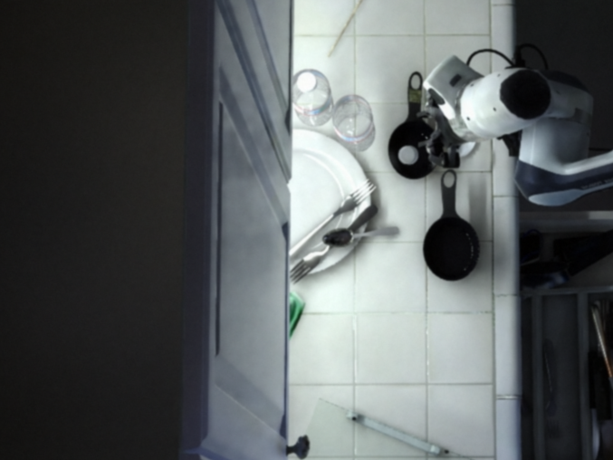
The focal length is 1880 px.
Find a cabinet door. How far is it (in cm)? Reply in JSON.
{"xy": [245, 418], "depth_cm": 185.7}
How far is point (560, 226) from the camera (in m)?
3.116
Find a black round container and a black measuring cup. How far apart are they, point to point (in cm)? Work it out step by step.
Black round container: pixel (410, 135), depth ≈ 298.2 cm
Black measuring cup: pixel (447, 257), depth ≈ 293.5 cm
Gap across the image ≈ 20.1 cm
Depth gap = 298.2 - 293.5 = 4.7 cm
Distance = √(gap across the image² + depth gap²) = √(20.1² + 4.7²) = 20.6 cm
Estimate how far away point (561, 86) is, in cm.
262.6
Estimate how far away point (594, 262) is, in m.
3.094
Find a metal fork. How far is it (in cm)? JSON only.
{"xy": [348, 203], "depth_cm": 294.3}
